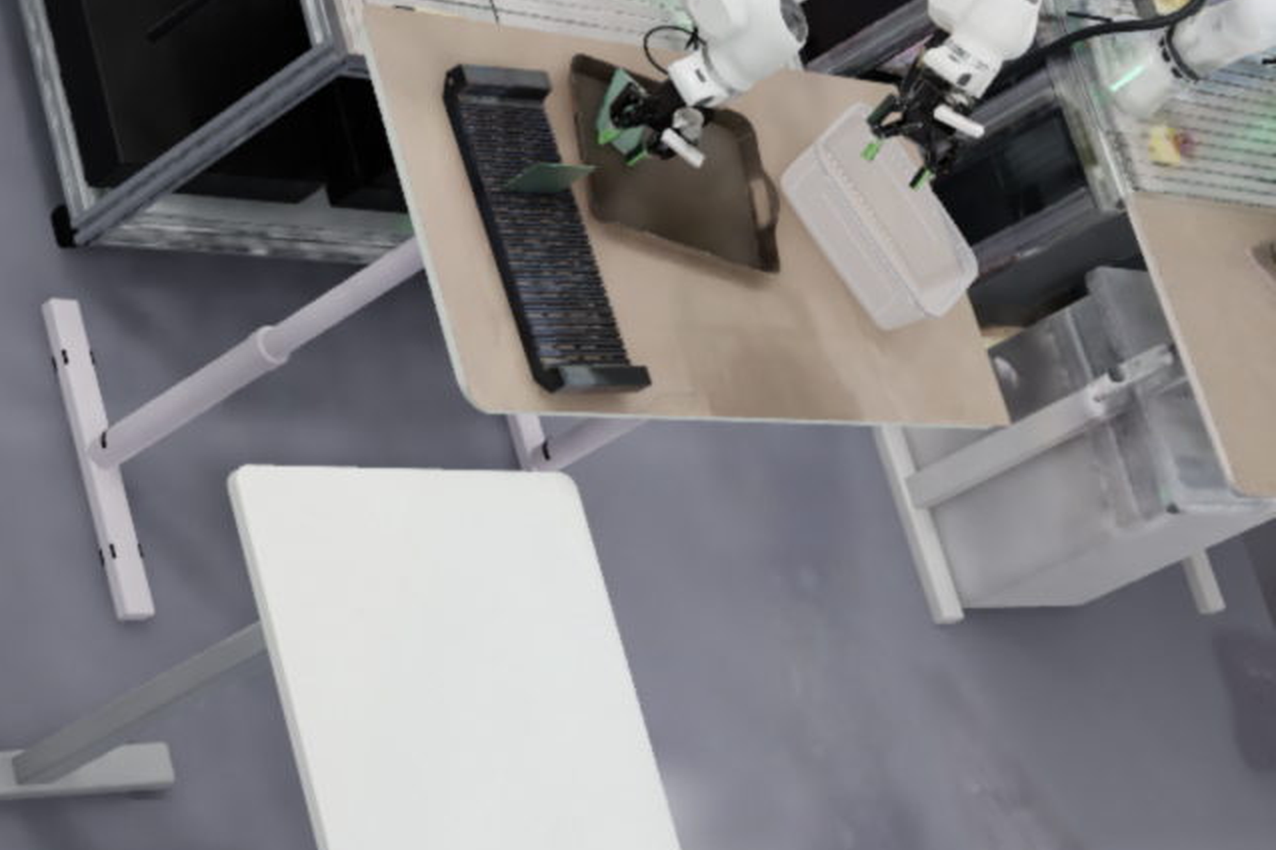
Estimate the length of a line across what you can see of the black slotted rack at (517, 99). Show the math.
Actual size ≈ 48.9 cm
Edge pixels: (486, 66), (597, 393)
Size in the image = √((597 - 486)² + (393 - 66)²) = 345 px
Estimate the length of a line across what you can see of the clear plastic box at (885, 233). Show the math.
Actual size ≈ 34.9 cm
Edge pixels: (818, 138), (943, 314)
Size in the image = √((943 - 818)² + (314 - 138)²) = 216 px
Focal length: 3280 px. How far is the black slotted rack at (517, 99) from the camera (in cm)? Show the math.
Depth = focal length · actual size / size in the image = 3280 · 48.9 / 345 = 464.9 cm
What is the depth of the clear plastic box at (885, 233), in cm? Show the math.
Depth = focal length · actual size / size in the image = 3280 · 34.9 / 216 = 530.0 cm
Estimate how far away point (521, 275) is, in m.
4.416
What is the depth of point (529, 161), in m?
4.533
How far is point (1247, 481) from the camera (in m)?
5.821
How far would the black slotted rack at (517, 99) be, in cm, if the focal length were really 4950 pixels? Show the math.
Depth = focal length · actual size / size in the image = 4950 · 48.9 / 345 = 701.6 cm
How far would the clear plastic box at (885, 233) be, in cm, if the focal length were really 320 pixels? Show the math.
Depth = focal length · actual size / size in the image = 320 · 34.9 / 216 = 51.7 cm
